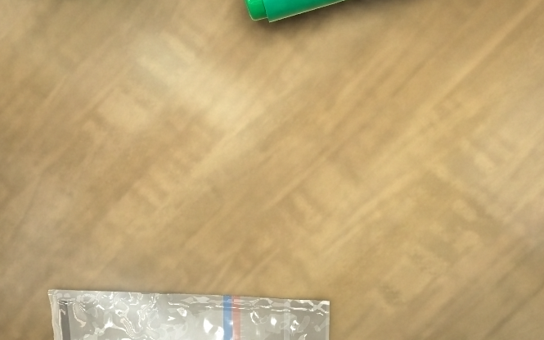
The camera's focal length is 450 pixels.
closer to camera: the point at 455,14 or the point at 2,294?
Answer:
the point at 455,14
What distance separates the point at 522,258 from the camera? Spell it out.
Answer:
one hundred thirty-eight millimetres
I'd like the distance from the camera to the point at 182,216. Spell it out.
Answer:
one hundred fifty-one millimetres
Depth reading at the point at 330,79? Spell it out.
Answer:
one hundred forty-three millimetres
